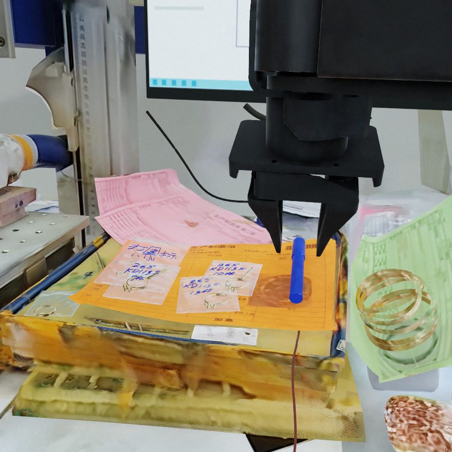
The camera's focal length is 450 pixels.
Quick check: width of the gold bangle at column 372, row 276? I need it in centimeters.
I'd estimate 5.8 cm.

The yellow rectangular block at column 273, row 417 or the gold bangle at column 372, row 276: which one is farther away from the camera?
It would be the gold bangle.

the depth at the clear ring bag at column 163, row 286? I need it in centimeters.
That's 39.1 cm.

